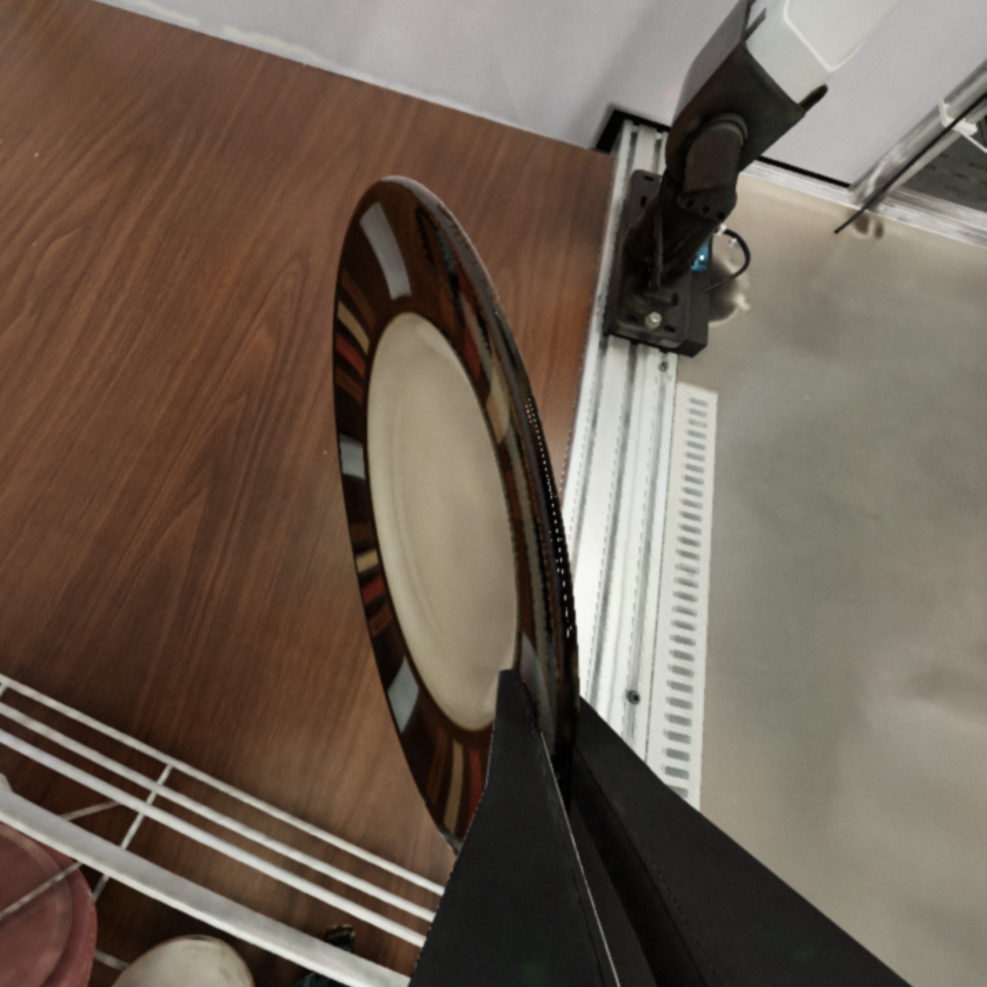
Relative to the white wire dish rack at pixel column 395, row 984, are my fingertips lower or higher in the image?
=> higher
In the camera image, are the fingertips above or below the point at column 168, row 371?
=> below
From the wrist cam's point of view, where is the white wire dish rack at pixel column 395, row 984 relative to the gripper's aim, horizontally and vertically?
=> left: 1.5 inches, then down: 5.8 inches
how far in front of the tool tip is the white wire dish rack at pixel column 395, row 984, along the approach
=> approximately 0.2 inches
